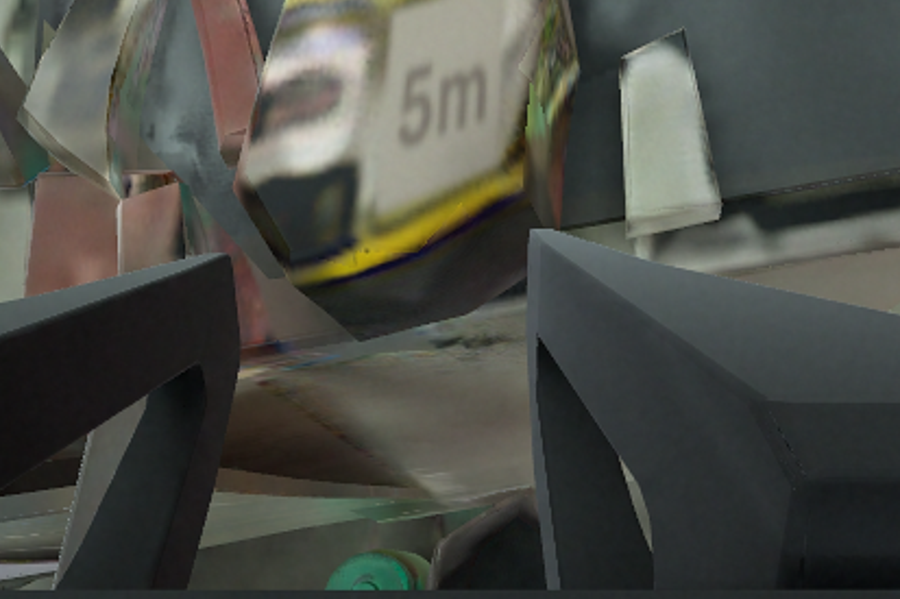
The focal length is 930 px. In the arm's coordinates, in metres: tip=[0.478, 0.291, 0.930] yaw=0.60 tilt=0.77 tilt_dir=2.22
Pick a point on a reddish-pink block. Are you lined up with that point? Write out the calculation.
Reddish-pink block: at (229, 68)
Where the gripper would land if lowered vertically: (501, 508)
Offset right in the image ~ -0.049 m
Offset up in the image ~ 0.074 m
Image right, in the arm's axes = (cos(yaw), sin(yaw)) = (cos(0.60), sin(0.60)) = (0.825, 0.565)
Image up, in the arm's axes = (-sin(yaw), cos(yaw)) = (-0.565, 0.825)
Move = offset right * image right + offset up * image up = -0.049 * (0.825, 0.565) + 0.074 * (-0.565, 0.825) = (-0.082, 0.033) m
New position = tip + move = (0.478, 0.291) + (-0.082, 0.033) = (0.396, 0.324) m
Length of the move = sqrt((-0.082)**2 + 0.033**2) = 0.088 m
Lined up (within 0.02 m)? 0.088 >= 0.02, so no
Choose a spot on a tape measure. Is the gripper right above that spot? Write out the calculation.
Tape measure: at (415, 92)
Where the gripper would land if lowered vertically: (501, 508)
Offset right in the image ~ -0.003 m
Offset up in the image ~ 0.054 m
Image right, in the arm's axes = (cos(yaw), sin(yaw)) = (cos(0.60), sin(0.60)) = (0.825, 0.565)
Image up, in the arm's axes = (-sin(yaw), cos(yaw)) = (-0.565, 0.825)
Move = offset right * image right + offset up * image up = -0.003 * (0.825, 0.565) + 0.054 * (-0.565, 0.825) = (-0.033, 0.043) m
New position = tip + move = (0.478, 0.291) + (-0.033, 0.043) = (0.445, 0.334) m
Length of the move = sqrt((-0.033)**2 + 0.043**2) = 0.054 m
Lined up (within 0.02 m)? 0.054 >= 0.02, so no
